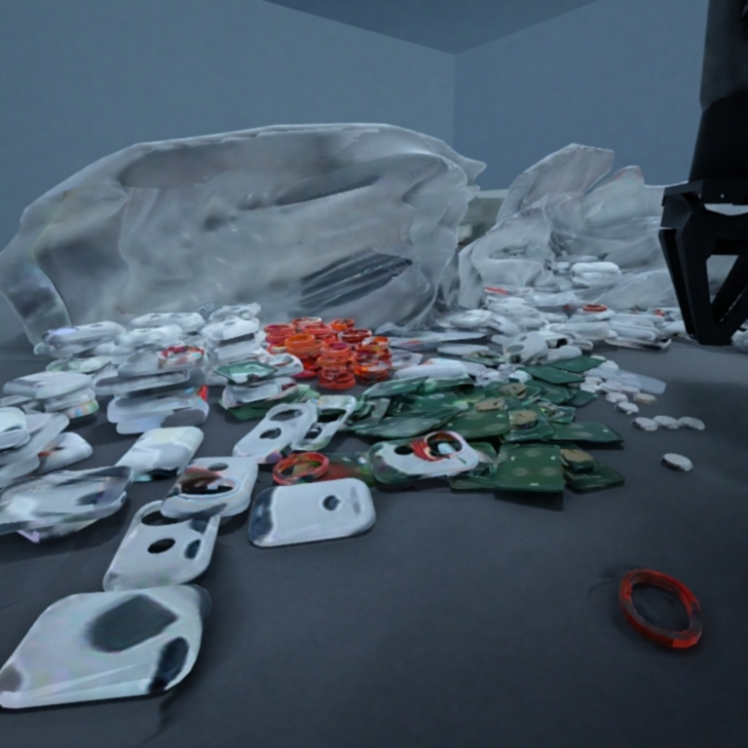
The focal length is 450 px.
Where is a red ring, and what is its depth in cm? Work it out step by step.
Pixel: (280, 477)
Endpoints: (272, 472), (329, 465)
Apparent size = sqrt((329 - 272)**2 + (472 - 465)**2) = 57 px
Real size ~ 2.7 cm
Distance from the camera = focal length * real size / apparent size = 450 * 2.7 / 57 = 21.3 cm
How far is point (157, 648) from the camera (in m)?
0.130
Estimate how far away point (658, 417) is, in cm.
27.6
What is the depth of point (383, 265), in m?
0.444
